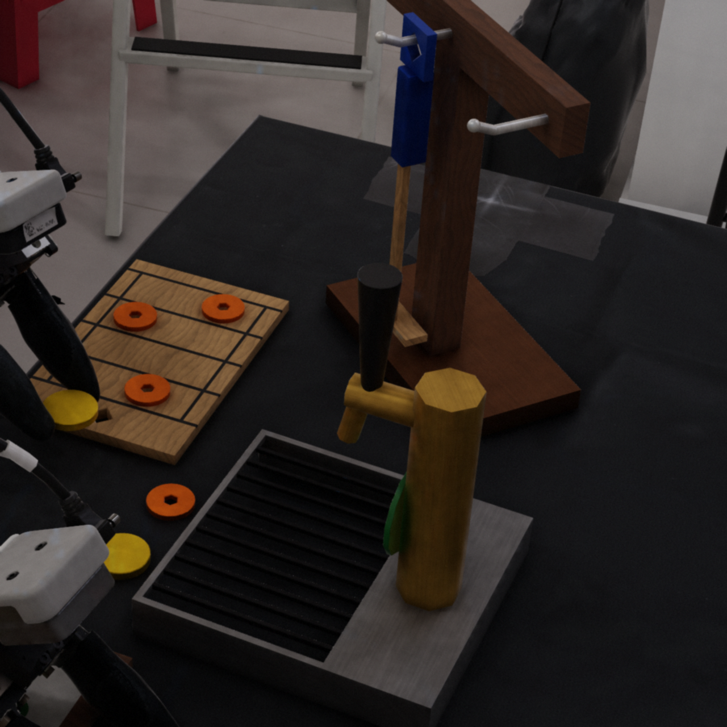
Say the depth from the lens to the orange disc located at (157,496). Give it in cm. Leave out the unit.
95.1
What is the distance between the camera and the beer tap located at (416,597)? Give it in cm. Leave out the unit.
86.3
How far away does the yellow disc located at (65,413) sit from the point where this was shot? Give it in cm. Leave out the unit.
94.7
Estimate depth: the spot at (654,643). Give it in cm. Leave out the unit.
89.1
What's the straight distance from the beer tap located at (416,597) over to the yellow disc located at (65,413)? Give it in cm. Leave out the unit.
22.0
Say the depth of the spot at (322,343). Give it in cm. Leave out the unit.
107.2
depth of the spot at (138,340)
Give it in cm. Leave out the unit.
105.2
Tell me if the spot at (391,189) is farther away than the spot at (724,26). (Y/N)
N.
